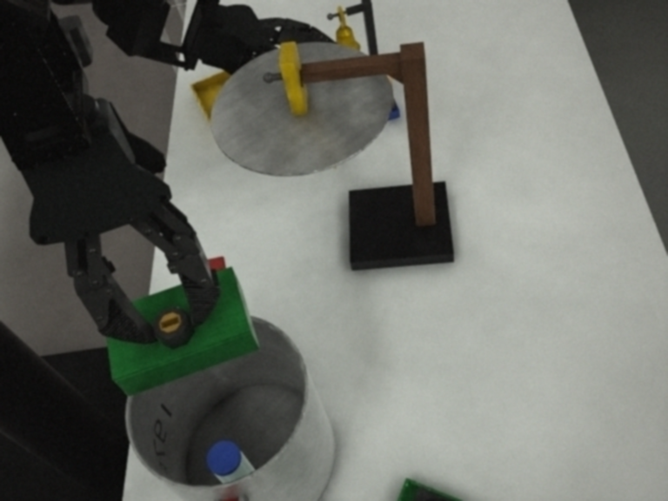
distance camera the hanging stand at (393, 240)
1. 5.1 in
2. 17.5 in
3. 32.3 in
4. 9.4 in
3. 32.3 in
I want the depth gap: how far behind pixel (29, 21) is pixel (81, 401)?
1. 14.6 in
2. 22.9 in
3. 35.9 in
3. 35.9 in
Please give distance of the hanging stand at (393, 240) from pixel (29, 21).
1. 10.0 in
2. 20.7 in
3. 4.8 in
2. 20.7 in
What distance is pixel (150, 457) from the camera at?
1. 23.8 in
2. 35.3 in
1. 23.8 in
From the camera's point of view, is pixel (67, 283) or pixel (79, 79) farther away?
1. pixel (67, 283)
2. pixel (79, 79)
1. pixel (67, 283)
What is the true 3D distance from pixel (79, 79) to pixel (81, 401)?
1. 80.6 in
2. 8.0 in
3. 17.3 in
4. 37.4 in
4. 37.4 in
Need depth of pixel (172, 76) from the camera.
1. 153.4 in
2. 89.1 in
2. 89.1 in
